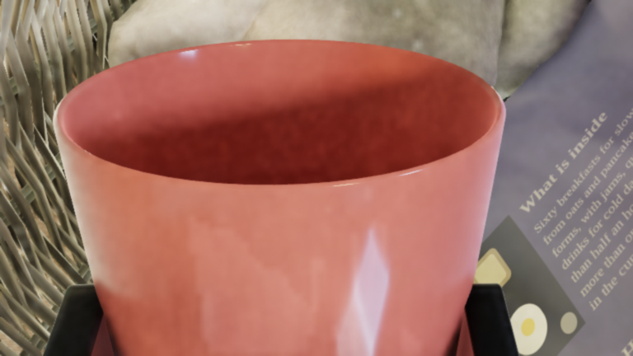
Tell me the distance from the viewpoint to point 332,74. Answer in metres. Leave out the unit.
0.150
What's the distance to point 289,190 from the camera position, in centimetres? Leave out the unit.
8.7
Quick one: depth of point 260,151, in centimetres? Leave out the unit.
15.6
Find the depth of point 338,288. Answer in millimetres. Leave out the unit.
95
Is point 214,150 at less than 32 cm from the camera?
yes
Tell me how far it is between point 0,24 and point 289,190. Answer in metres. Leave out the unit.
0.125
